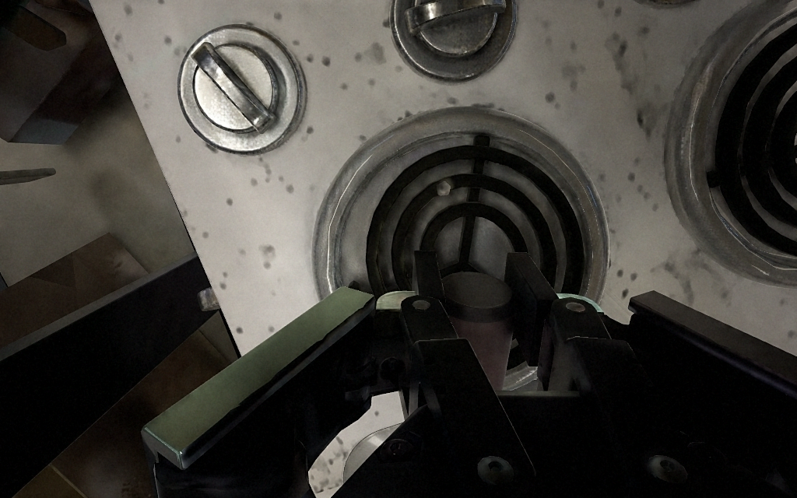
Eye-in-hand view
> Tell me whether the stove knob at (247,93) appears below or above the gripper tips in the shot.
above
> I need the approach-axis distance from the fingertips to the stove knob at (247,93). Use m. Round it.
0.05 metres
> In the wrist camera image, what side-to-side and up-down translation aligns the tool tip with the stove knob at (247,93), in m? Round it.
left by 0.08 metres and up by 0.05 metres
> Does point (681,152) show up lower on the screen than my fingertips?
no
